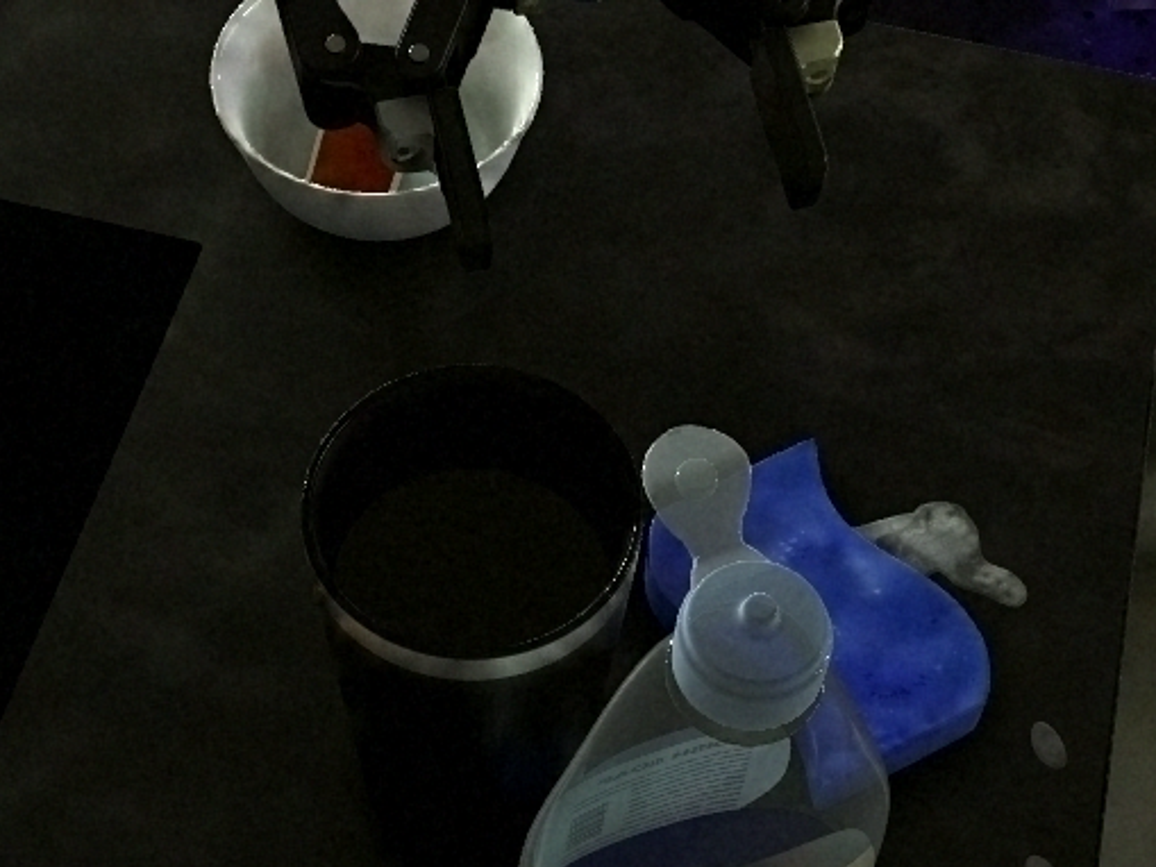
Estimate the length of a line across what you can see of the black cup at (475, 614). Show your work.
Actual size ≈ 8.4 cm
Endpoints: (329, 651), (633, 575)
Apparent size = √((633 − 329)² + (651 − 575)²) = 313 px
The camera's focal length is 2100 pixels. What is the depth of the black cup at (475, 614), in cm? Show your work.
Distance from the camera = focal length × actual size ÷ apparent size = 2100 × 8.4 ÷ 313 = 56.4 cm
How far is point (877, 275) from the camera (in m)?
0.77
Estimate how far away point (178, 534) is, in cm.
70.8
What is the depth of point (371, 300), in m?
0.76
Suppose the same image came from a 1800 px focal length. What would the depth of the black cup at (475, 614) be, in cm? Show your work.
Distance from the camera = focal length × actual size ÷ apparent size = 1800 × 8.4 ÷ 313 = 48.3 cm
